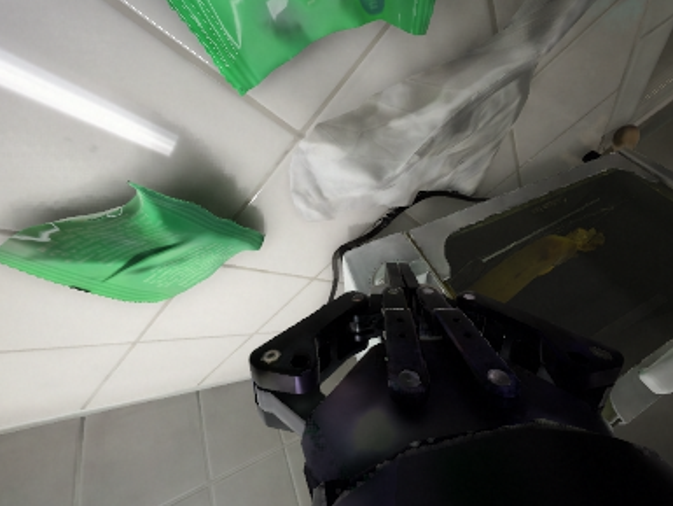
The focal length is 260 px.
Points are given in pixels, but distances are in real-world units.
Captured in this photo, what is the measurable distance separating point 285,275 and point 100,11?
187 mm

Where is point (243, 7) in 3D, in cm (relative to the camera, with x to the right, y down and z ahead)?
(-3.0, -8.2, 9.1)

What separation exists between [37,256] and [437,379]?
6.91 inches

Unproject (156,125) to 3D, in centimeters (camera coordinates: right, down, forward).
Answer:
(-7.3, -5.3, 11.6)

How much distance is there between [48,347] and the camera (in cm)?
20.0

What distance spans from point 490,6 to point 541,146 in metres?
0.177

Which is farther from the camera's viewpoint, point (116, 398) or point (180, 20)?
point (116, 398)

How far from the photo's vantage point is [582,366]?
0.074 metres

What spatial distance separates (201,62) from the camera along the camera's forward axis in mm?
105

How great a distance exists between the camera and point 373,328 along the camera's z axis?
0.406ft

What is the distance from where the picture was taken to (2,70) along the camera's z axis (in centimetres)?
9.1

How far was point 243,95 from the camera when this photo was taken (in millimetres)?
119

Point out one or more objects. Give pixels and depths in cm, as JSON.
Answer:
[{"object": "crumpled white wrapper", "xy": [427, 137], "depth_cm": 12.6}, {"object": "green wrapper", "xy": [193, 238], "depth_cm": 14.4}]

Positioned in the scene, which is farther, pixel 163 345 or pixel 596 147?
pixel 596 147

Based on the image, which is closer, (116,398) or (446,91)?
(446,91)

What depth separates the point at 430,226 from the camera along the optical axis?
0.219m

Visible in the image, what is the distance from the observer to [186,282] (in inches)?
7.43

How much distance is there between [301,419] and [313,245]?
6.30 inches
